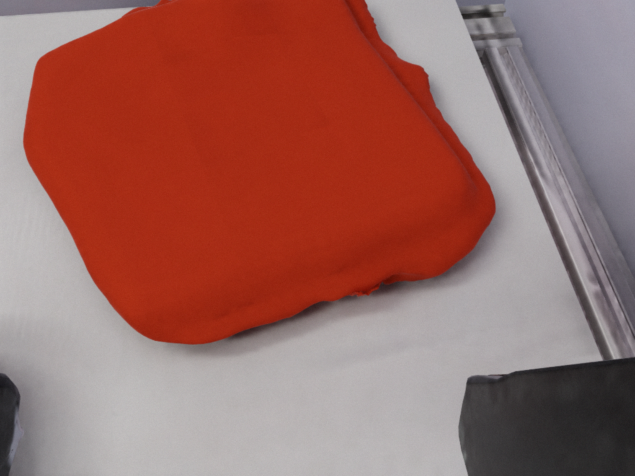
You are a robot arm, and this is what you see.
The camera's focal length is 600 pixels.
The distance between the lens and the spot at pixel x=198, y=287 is 30 centimetres.
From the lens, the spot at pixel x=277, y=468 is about 30 centimetres away.
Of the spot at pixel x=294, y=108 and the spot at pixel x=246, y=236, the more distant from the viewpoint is the spot at pixel x=294, y=108.
